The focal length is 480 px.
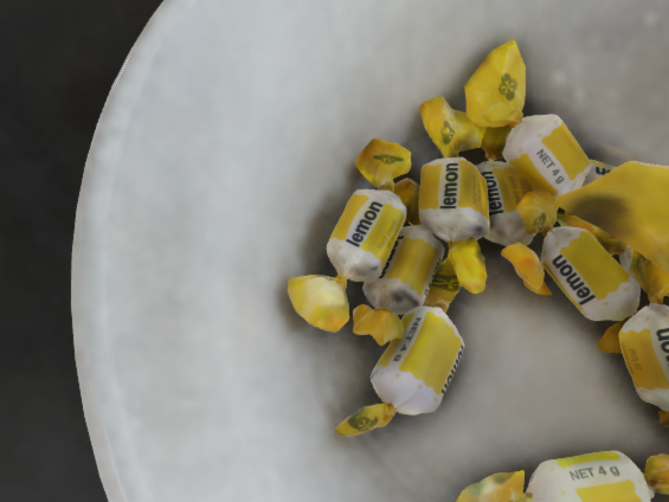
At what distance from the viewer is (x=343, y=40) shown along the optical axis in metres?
0.11

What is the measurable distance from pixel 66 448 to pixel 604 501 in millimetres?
123

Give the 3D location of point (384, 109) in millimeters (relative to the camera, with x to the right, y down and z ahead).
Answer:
(13, -37, 127)

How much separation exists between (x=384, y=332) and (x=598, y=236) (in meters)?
0.07

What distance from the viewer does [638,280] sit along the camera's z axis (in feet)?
0.38

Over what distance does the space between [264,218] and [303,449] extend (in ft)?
0.15

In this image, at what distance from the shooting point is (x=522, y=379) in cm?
11.9

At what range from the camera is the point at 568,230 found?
121 mm

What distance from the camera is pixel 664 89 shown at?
4.88 inches

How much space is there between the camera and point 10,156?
155 millimetres

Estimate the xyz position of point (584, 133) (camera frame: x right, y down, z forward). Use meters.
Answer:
(0.072, -0.034, 0.139)

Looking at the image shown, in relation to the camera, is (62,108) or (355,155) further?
(62,108)

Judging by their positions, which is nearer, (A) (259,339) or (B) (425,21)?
(A) (259,339)

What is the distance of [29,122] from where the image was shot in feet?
0.53

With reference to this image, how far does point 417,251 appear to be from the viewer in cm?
11.7

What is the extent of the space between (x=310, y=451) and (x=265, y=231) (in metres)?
0.05

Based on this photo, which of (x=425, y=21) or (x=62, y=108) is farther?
(x=62, y=108)

